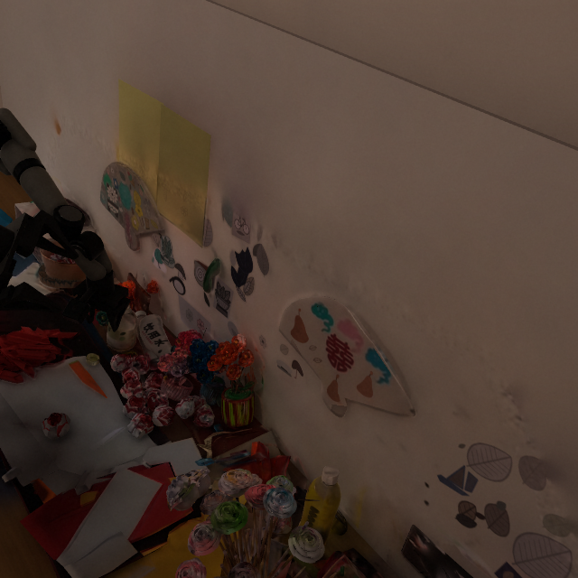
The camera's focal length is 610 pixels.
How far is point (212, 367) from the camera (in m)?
1.324
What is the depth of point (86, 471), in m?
1.204
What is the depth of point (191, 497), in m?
0.926
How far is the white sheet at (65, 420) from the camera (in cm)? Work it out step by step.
Physical size ≈ 20.3 cm
Edges: (38, 440), (114, 387)
Apparent size = √((114 − 38)² + (440 − 387)²) = 93 px
Distance from the camera = focal length × physical size / apparent size = 610 × 20.3 / 93 = 133.2 cm
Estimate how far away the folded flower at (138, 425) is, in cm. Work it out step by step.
Physical size ≈ 5.2 cm
Edges: (130, 433), (150, 416)
Apparent size = √((150 − 130)² + (433 − 416)²) = 26 px
Distance from the camera = focal length × physical size / apparent size = 610 × 5.2 / 26 = 122.0 cm
